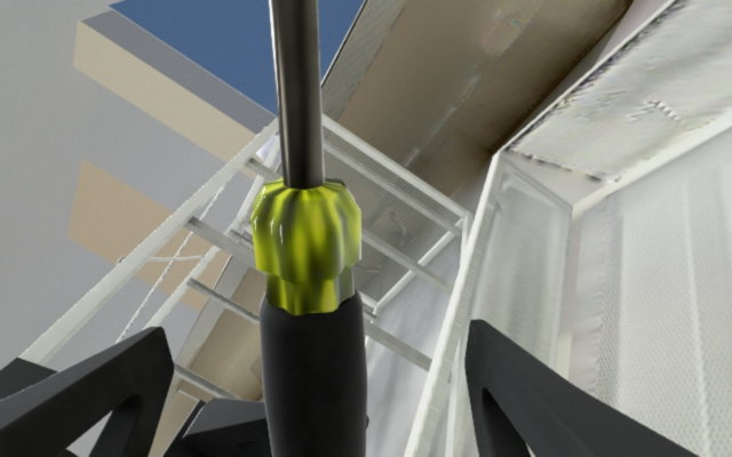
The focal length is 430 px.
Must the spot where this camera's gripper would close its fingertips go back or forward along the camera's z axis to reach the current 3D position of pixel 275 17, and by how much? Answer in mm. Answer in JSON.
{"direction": "back", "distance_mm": 22}

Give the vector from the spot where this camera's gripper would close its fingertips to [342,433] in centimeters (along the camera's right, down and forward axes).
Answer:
(0.6, 2.6, 1.1)

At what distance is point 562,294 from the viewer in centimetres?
38.0

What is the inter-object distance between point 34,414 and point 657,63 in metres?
0.403

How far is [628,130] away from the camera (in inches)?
14.55

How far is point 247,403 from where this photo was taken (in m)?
0.168

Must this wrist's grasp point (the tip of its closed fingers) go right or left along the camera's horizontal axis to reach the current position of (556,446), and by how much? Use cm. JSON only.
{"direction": "right", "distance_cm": 3.7}

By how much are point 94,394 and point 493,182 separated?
0.382 m

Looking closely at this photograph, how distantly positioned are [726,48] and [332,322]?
1.186 feet

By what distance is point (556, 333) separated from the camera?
35.6cm

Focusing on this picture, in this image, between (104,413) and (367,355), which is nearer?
(104,413)

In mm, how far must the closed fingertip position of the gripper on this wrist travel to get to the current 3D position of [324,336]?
4

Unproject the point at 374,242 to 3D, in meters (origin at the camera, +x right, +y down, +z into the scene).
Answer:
(0.011, 0.018, 0.535)

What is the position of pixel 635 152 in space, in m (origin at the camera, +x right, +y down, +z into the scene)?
(0.239, -0.068, 0.382)

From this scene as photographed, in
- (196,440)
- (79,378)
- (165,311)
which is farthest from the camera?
(165,311)

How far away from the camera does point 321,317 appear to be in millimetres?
98

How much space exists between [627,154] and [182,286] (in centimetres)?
60.4

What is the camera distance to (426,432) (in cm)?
27.0

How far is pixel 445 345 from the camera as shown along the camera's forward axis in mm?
302

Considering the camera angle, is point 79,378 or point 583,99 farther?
point 583,99

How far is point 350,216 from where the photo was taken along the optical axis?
94 mm

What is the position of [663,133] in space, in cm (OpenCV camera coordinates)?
(25.0, -8.0, 36.0)

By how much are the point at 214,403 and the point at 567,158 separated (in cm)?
37.2

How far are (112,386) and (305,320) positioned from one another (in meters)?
0.039

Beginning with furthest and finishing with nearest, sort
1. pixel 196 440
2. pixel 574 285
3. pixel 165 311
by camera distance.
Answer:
1. pixel 165 311
2. pixel 574 285
3. pixel 196 440

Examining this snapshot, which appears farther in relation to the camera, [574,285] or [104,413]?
[574,285]

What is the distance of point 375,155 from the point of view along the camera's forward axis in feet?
2.172
